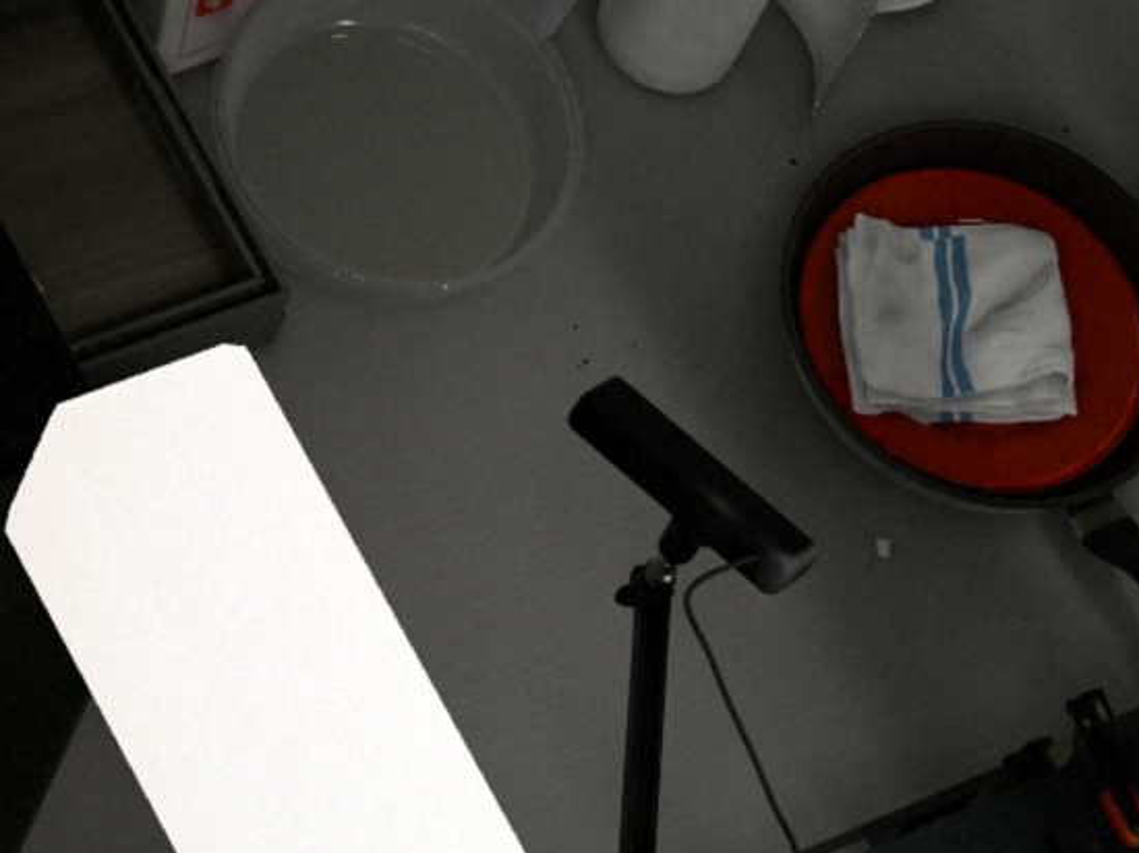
Prompt: Tell me if the white blue striped towel at x=997, y=286 would slide into a 0.31m opening without touching the sides. Answer in JSON.
Response: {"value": true}

